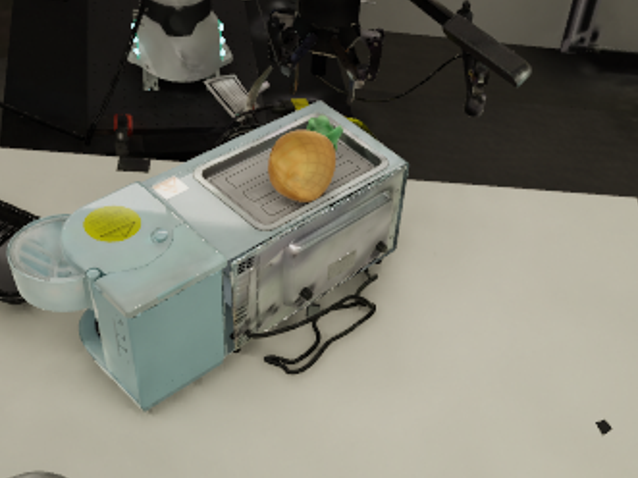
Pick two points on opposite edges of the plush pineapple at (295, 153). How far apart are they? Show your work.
Actual span ~ 8.0 cm
Edges: (274, 146), (335, 167)
Span in pixels = sqrt((335 - 274)**2 + (167 - 146)**2) = 65 px
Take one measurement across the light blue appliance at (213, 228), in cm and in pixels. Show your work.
Actual span ~ 24.5 cm
Edges: (175, 166), (274, 325)
Span in pixels = sqrt((274 - 175)**2 + (325 - 166)**2) = 187 px
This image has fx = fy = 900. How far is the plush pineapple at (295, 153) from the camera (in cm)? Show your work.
Depth = focal length * actual span / span in pixels = 900 * 8.0 / 65 = 110.8 cm
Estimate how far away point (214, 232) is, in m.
1.094
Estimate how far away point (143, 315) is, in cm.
100.7
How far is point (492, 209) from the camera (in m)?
1.519
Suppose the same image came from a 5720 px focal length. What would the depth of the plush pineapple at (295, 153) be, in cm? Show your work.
Depth = focal length * actual span / span in pixels = 5720 * 8.0 / 65 = 704.0 cm
